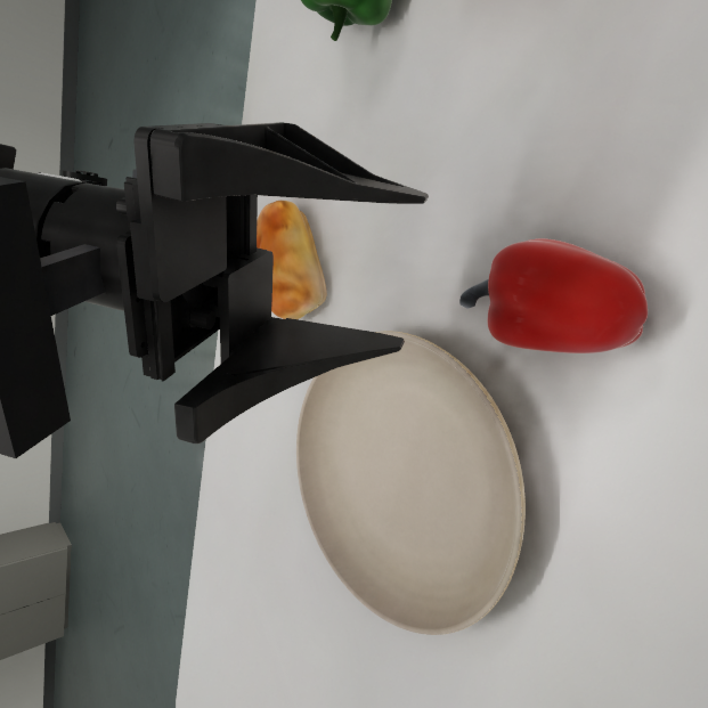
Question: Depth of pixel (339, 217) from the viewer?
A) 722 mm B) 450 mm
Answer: B)

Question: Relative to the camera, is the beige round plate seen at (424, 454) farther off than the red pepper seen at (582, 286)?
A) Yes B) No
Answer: A)

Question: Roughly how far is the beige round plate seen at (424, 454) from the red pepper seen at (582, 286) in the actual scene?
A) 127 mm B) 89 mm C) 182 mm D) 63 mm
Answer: C)

